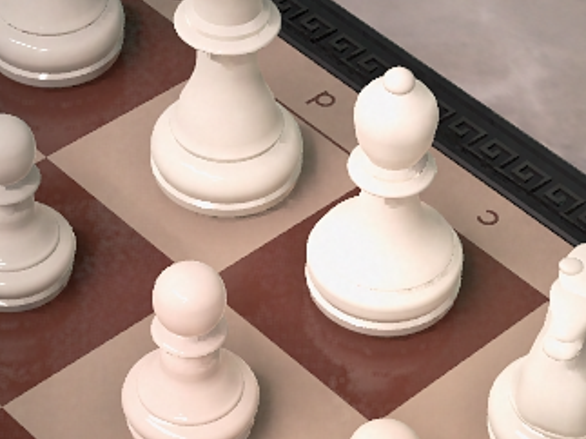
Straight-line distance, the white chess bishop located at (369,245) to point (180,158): 3.1 centimeters.
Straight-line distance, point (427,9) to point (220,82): 7.6 centimeters.
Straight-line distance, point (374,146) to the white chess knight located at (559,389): 3.6 centimeters.
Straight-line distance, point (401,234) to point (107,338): 3.8 centimeters.
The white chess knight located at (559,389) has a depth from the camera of 23.2 centimeters.
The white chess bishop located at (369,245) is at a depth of 25.3 centimeters.
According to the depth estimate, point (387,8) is 33.1 centimeters from the camera.
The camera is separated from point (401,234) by 25.2 centimeters.
